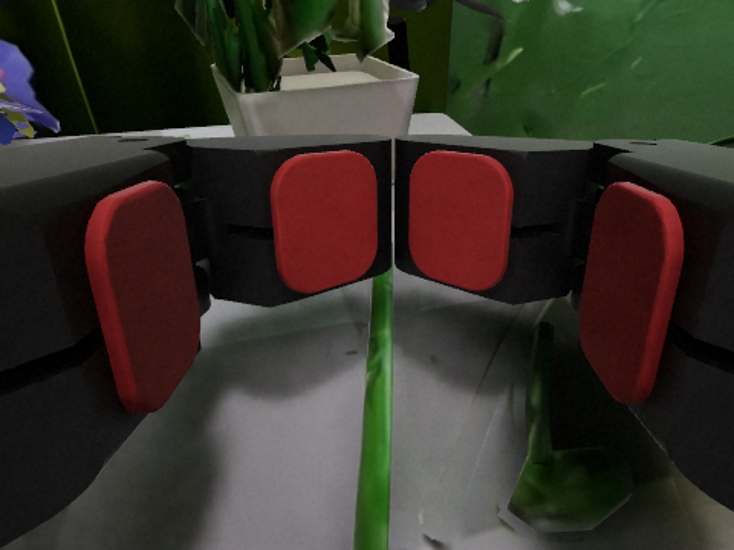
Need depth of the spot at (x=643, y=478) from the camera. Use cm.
11.5
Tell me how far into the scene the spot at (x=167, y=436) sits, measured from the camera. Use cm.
13.4
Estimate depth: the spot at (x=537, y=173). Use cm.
10.5
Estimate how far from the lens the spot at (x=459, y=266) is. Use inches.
4.7
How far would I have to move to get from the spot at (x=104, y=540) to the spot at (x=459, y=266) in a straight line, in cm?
10.4
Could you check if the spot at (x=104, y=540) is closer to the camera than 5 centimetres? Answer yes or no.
no
